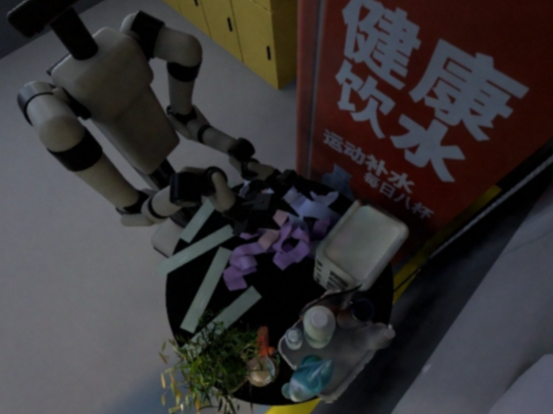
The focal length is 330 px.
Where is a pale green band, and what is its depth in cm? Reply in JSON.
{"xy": [212, 276], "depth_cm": 115.6}
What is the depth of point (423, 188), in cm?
89.9
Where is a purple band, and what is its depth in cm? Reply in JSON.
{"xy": [283, 257], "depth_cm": 114.4}
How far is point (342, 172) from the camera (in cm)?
119.1
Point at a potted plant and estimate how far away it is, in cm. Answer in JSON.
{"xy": [231, 364], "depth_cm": 83.2}
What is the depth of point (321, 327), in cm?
62.2
